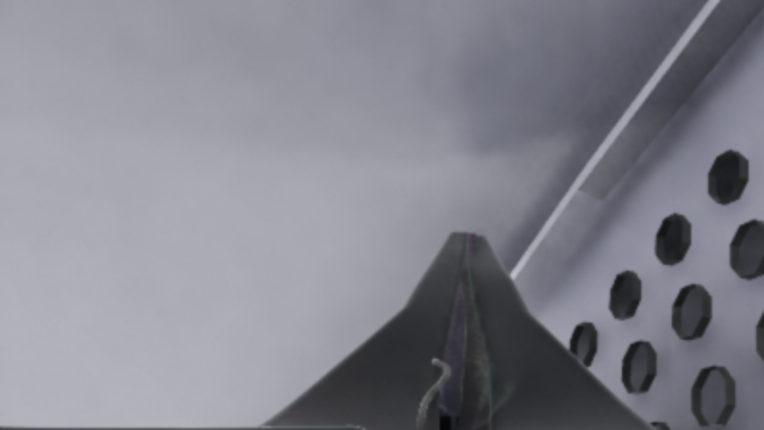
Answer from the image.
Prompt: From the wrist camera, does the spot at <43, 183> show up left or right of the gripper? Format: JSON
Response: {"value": "left"}

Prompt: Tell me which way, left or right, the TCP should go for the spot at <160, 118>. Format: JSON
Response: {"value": "left"}

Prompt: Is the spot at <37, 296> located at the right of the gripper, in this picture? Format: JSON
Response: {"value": false}

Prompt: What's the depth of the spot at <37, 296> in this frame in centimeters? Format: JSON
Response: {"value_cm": 20.9}

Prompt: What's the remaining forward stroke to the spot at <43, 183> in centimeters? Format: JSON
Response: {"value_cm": 3.0}

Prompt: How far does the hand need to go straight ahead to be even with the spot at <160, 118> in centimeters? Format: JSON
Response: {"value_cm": 3.1}

